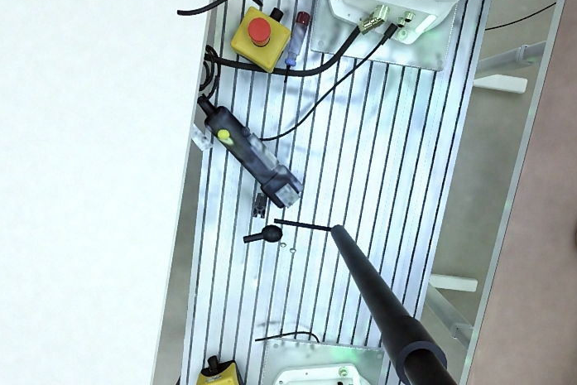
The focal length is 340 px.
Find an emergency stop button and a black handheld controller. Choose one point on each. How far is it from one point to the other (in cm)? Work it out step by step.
Emergency stop button: at (256, 32), depth ≈ 50.1 cm
Black handheld controller: at (247, 151), depth ≈ 59.8 cm
Offset in the image plane ≈ 16.7 cm
Depth offset = 59.8 - 50.1 = 9.7 cm
Total distance = √(offset in the image plane² + depth offset²) = √(16.7² + 9.7²) = 19.3 cm
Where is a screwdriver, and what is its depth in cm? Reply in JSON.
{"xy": [298, 26], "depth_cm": 57.9}
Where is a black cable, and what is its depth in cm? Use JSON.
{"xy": [215, 3], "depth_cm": 38.1}
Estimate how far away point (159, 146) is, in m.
0.510
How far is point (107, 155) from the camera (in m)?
0.509
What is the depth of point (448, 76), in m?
0.626
